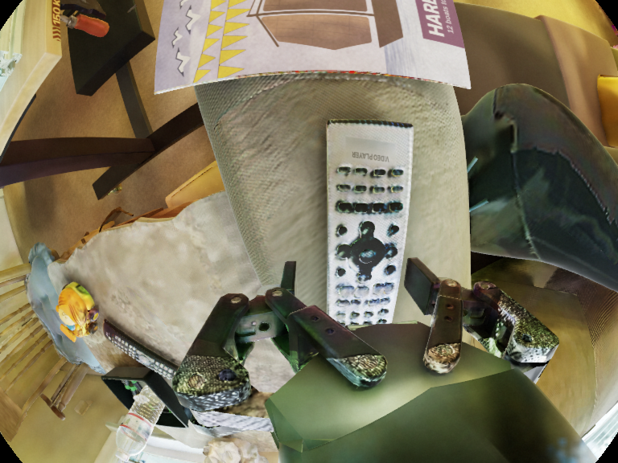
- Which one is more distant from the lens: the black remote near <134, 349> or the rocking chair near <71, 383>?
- the rocking chair
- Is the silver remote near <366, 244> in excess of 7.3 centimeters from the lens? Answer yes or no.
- yes
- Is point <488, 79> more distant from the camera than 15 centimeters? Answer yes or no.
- yes
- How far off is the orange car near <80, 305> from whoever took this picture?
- 32.1 centimeters
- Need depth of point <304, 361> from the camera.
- 9.4 centimeters
